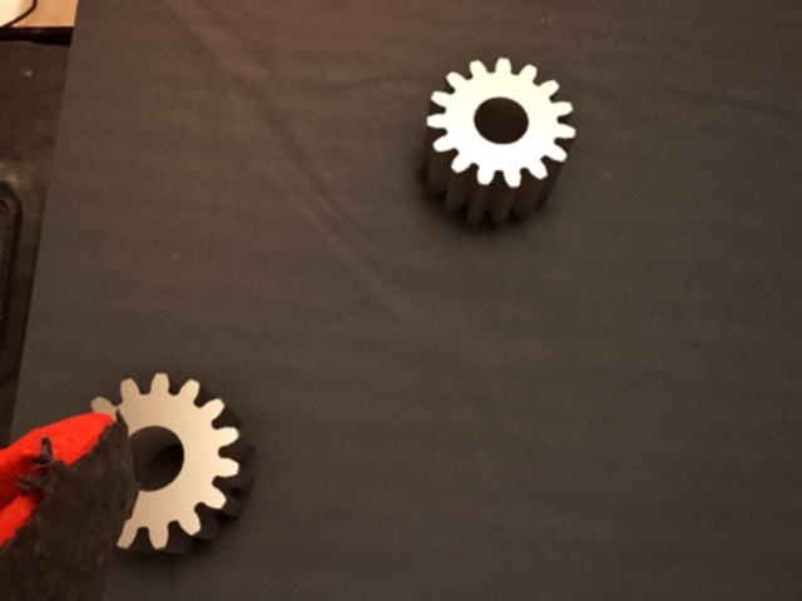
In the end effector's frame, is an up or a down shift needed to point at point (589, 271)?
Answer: down
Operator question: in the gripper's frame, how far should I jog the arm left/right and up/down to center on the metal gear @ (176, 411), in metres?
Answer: left: 0.064 and down: 0.049
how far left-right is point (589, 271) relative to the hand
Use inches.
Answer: right: 1.8
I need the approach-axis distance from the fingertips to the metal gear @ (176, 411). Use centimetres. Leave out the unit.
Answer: 8.8
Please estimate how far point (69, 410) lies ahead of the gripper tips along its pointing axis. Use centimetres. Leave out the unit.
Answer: 11.0
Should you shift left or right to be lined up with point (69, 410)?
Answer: left
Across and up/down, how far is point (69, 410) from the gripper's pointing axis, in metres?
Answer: left: 0.101 and down: 0.061
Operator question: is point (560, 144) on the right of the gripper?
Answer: yes
